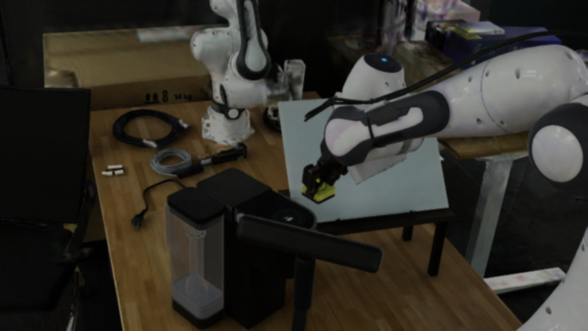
[request] Check which of the black stand at pixel (437, 247) and the surface at (126, 66) is farther from the camera. Reply in plain English.
[reply] Comparing the surface at (126, 66) and the black stand at pixel (437, 247), the more distant object is the surface at (126, 66).
[request] Which of the two, the black coiled cable at pixel (179, 122) or the water tank lid at pixel (206, 212), is further from the camera? Reply in plain English.
[reply] From the camera's viewpoint, the farther of the black coiled cable at pixel (179, 122) and the water tank lid at pixel (206, 212) is the black coiled cable.
[request] which is deeper the surface at (476, 322) or the yellow square block at pixel (327, 191)
Reply in plain English.
[reply] Depth comparison of the surface at (476, 322) and the yellow square block at pixel (327, 191): the farther is the surface at (476, 322).
[request] What depth does the camera see the surface at (396, 274) at? No need to be exact. Reply in plain English.
[reply] The distance between the lens and the surface at (396, 274) is 175 centimeters.
